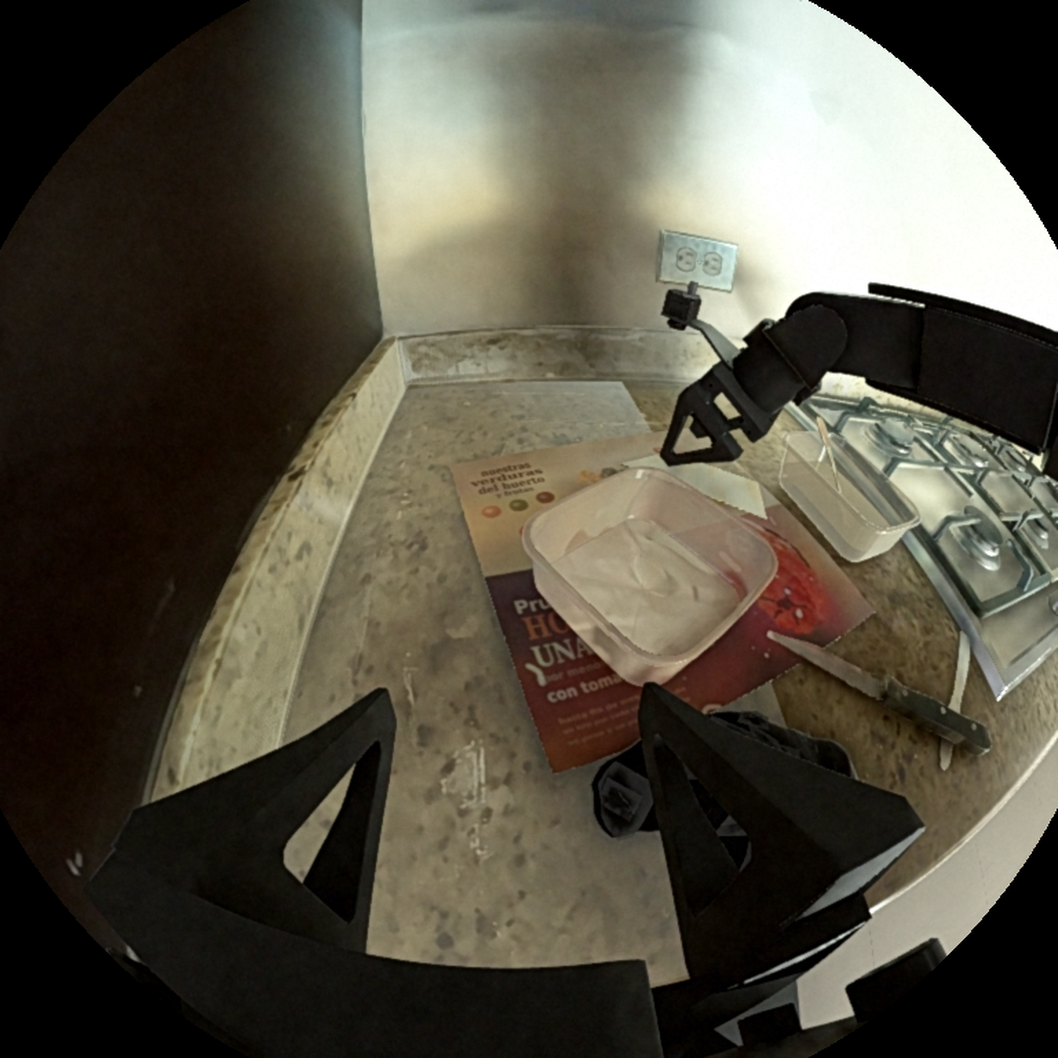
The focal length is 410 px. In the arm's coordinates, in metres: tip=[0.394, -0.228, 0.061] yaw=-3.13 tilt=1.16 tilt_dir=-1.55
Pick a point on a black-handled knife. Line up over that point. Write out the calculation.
Black-handled knife: pixel (926, 714)
Spot straight below the gripper: (524, 788)
Gap right in the picture ≈ 0.278 m
Gap up in the picture ≈ -0.016 m (measured in the arm's xy plane; from this camera angle, the point appears above the landing spot)
Picture right, in the arm's axes = (cos(yaw), sin(yaw)) = (cos(-3.13), sin(-3.13)) = (-1.000, -0.012)
Picture up, in the arm's axes = (-sin(yaw), cos(yaw)) = (0.012, -1.000)
Move = gap right * picture right + gap up * picture up = 0.278 * (-1.000, -0.012) + (-0.016) * (0.012, -1.000) = (-0.278, 0.013) m
New position = tip + move = (0.394, -0.228) + (-0.278, 0.013) = (0.116, -0.215) m
Distance to move = sqrt((-0.278)^2 + 0.013^2) = 0.278 m
Lined up already (within 0.02 m)? 0.278 >= 0.02, so no
